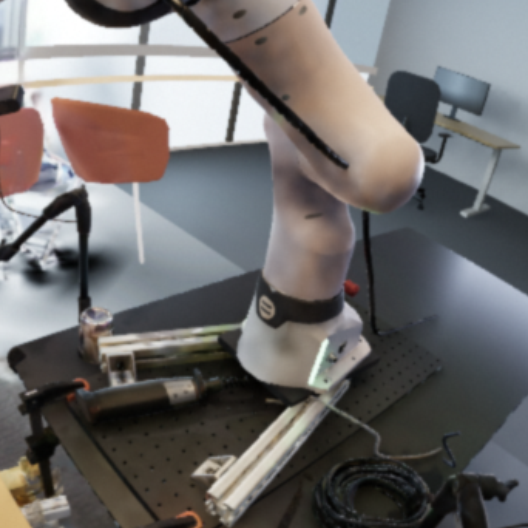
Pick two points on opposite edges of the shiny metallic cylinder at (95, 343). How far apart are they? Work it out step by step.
Physical size ~ 8.9 cm
Edges: (94, 364), (99, 307)
Size in pixels = sqrt((99 - 94)**2 + (364 - 307)**2) = 57 px
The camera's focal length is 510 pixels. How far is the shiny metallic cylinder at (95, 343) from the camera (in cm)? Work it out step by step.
Distance from the camera = focal length * physical size / size in pixels = 510 * 8.9 / 57 = 79.6 cm
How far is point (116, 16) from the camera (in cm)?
31.3
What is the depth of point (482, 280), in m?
1.296
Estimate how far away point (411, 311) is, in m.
1.078
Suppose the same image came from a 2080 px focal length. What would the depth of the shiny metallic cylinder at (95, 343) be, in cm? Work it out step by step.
Distance from the camera = focal length * physical size / size in pixels = 2080 * 8.9 / 57 = 324.8 cm
